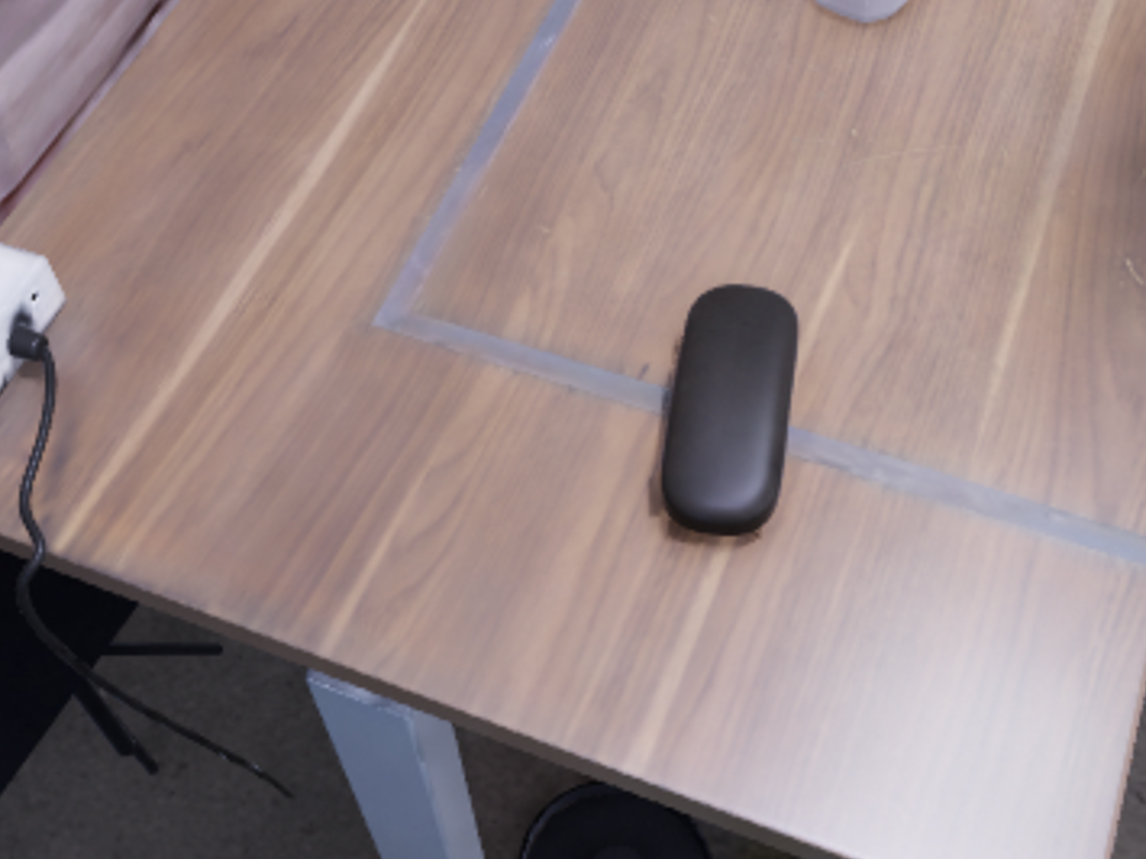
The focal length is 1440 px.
What would you say the width of the black case at [727, 421] is?
[a] 65 millimetres [b] 120 millimetres
=> a
Camera distance of the black case at [727, 421]?
[a] 434 millimetres [b] 772 millimetres
=> b
